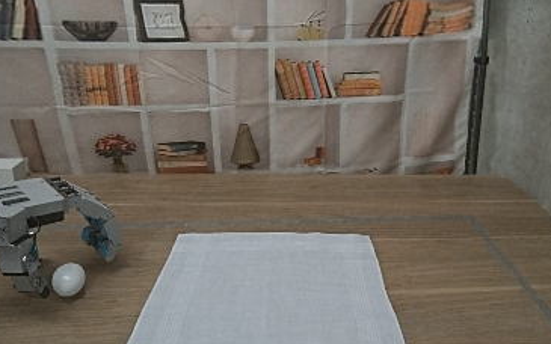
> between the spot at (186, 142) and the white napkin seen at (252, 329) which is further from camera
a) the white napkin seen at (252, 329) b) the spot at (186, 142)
b) the spot at (186, 142)
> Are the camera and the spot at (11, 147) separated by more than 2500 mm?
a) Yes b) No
b) No
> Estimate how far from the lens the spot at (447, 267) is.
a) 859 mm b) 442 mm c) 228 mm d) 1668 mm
a) 859 mm
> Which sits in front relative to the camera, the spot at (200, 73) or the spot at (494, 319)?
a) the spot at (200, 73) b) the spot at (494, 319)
b) the spot at (494, 319)
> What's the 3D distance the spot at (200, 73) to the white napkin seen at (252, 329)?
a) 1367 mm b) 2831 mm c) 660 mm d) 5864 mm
c) 660 mm
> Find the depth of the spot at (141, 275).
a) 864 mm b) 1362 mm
a) 864 mm
